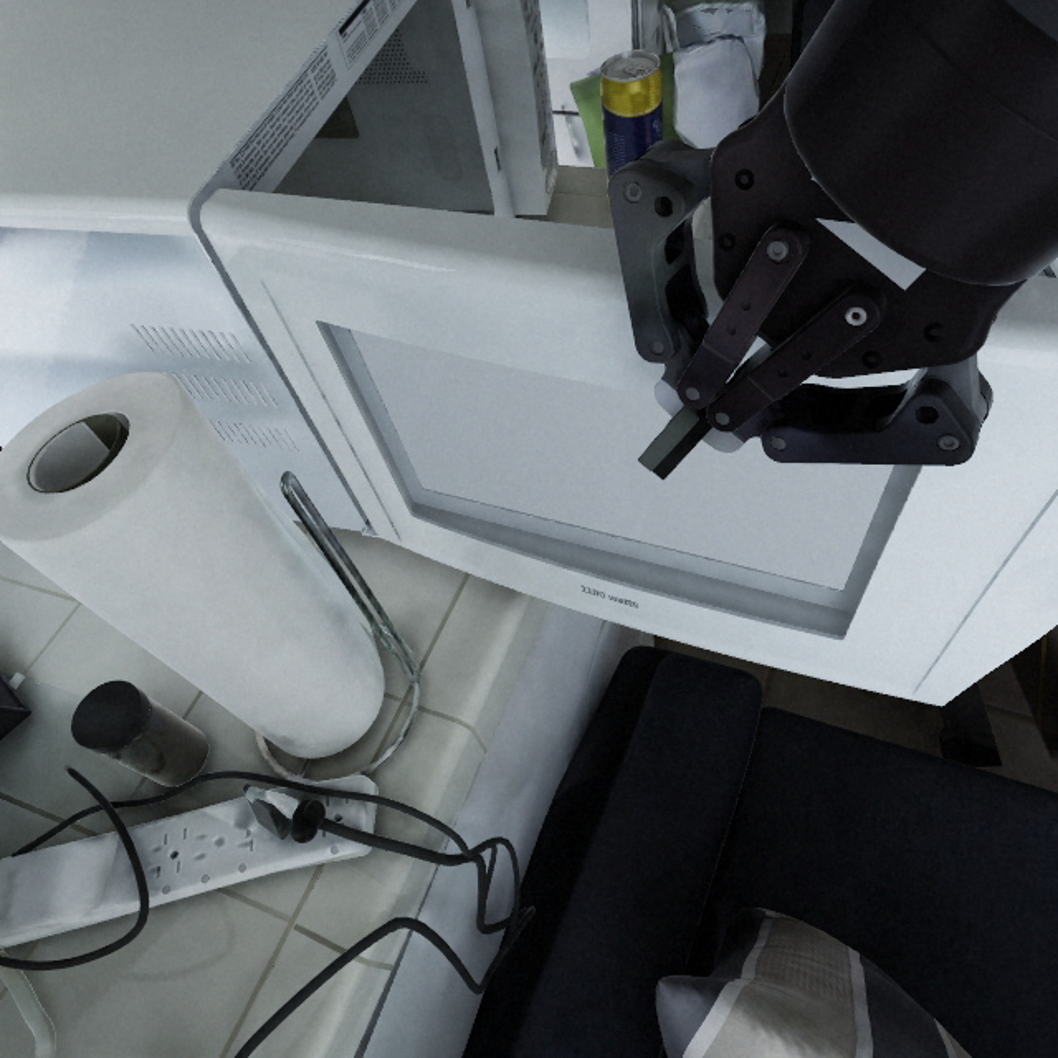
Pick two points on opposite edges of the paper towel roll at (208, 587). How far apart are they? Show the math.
True size ~ 11.4 cm
Opposite edges: (153, 654), (298, 481)
Size in pixels = sqrt((298 - 153)**2 + (654 - 481)**2) = 226 px
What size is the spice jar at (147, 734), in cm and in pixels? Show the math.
True size ~ 9.6 cm
Opposite edges: (81, 701), (204, 763)
Size in pixels = sqrt((204 - 81)**2 + (763 - 701)**2) = 138 px
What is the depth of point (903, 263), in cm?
18.1
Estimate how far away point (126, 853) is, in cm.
48.2
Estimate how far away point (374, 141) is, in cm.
74.6
